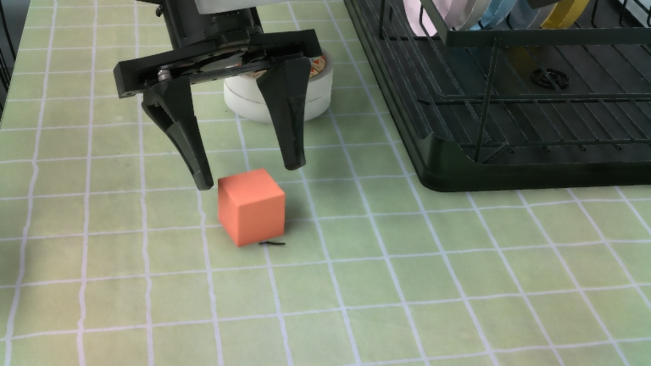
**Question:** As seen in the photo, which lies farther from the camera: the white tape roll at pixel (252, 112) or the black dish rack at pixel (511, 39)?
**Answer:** The white tape roll

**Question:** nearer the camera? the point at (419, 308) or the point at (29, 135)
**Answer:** The point at (419, 308)

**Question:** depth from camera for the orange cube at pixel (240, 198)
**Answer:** 59.6 cm

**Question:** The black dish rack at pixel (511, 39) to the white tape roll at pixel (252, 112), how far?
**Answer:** 22.8 cm

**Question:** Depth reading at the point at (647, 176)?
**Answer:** 69.8 cm

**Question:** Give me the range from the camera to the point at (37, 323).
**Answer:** 53.9 cm

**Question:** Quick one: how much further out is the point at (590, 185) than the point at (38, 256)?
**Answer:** 10.2 cm

